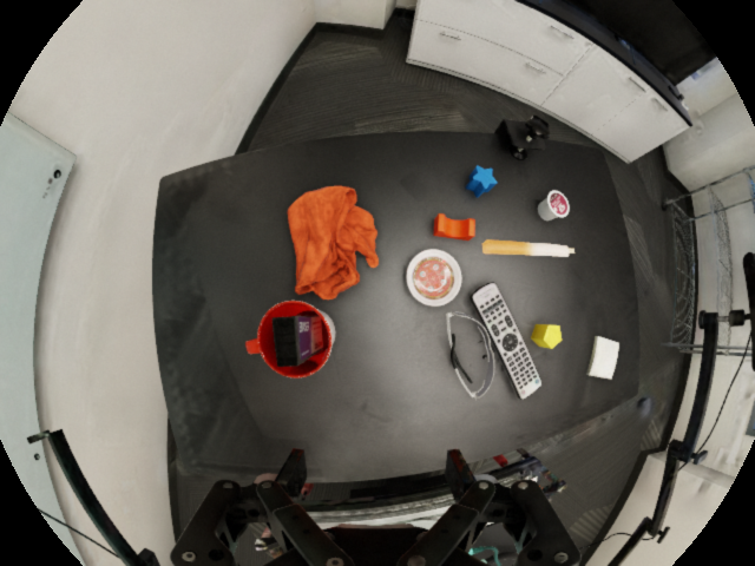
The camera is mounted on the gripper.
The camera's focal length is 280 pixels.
Reaching point 381,456 means the fingers travel 0.7 centimetres to the right, 16.4 centimetres down and 25.3 centimetres forward.
The side offset from the fingertips to the clear safety glasses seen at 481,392 works out to 16.7 centimetres to the right.
The up/down offset of the small dish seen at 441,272 from the tool axis, in the end effector's frame, is 13.8 centimetres up.
The black eraser lies to the gripper's left.
The sideways correction needed to align the end effector with the small dish is 10.0 centimetres to the right.
Relative to the jaws and in their own frame, the orange cloth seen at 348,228 is 4.4 centimetres to the left, 20.6 centimetres up and 25.9 centimetres forward.
The end effector reaches the remote control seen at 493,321 with its fingertips after moving 18.1 centimetres to the right, 6.2 centimetres up and 24.9 centimetres forward.
Measured sideways from the fingers, the position of point 527,387 is 25.0 centimetres to the right.
